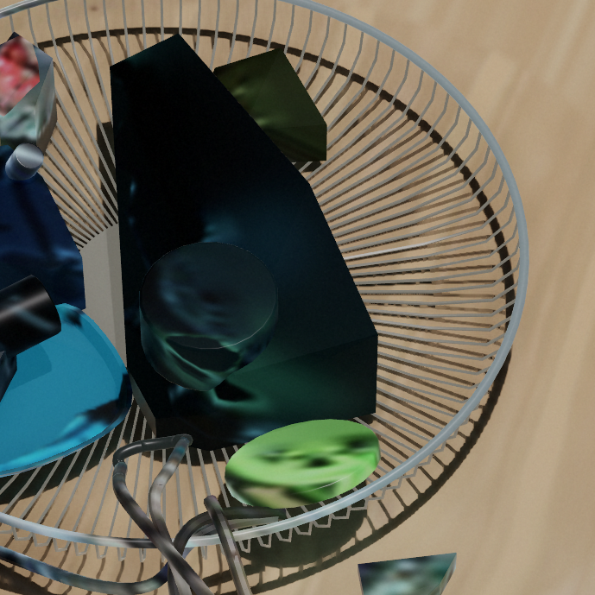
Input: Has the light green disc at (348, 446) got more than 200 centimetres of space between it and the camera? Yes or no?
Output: No.
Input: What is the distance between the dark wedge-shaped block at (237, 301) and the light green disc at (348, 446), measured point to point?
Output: Straight line: 8 centimetres.
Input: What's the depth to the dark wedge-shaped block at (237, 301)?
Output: Looks like 153 centimetres.
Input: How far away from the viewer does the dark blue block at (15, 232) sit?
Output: The depth is 159 centimetres.
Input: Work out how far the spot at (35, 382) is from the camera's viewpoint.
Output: I'd estimate 158 centimetres.
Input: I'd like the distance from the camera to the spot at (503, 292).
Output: I'd say 161 centimetres.
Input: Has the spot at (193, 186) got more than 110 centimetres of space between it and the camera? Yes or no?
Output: Yes.
